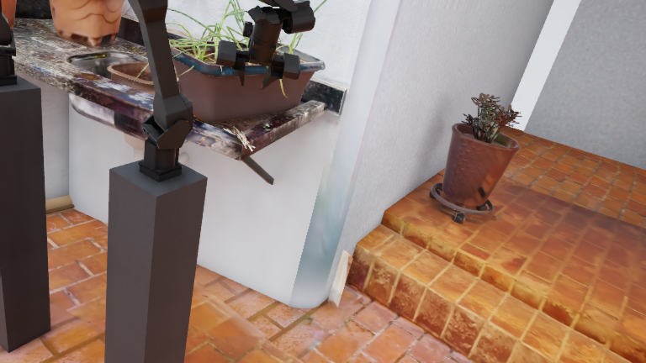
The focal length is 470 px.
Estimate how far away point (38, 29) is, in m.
1.735
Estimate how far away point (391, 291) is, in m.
2.101
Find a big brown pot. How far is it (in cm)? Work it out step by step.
Position in the image: (477, 163)
Edges: (449, 146), (504, 171)
Size in the image = √((504 - 449)² + (171 - 146)²) = 60 px
Real size ≈ 29.4 cm
Distance = focal length · real size / size in the image = 470 · 29.4 / 60 = 230.3 cm
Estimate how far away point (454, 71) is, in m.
2.362
